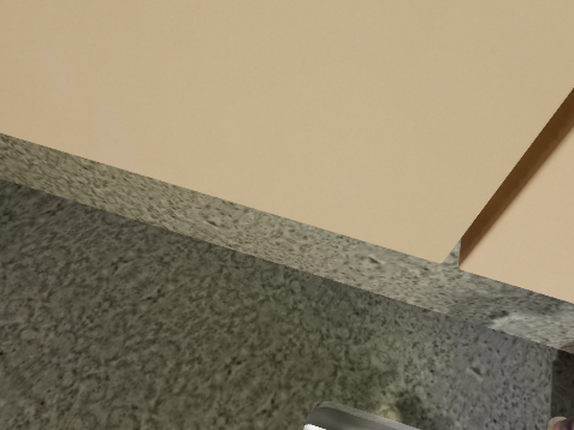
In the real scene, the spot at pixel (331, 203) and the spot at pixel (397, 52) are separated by 0.045 m, point to point.
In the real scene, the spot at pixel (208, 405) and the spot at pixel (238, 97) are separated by 0.633 m, point to point.
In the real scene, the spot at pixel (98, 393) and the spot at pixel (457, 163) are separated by 0.678 m, point to point.
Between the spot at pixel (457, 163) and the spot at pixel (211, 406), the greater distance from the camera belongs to the spot at pixel (211, 406).
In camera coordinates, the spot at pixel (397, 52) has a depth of 0.079 m.
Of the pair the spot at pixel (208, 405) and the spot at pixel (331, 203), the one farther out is the spot at pixel (208, 405).
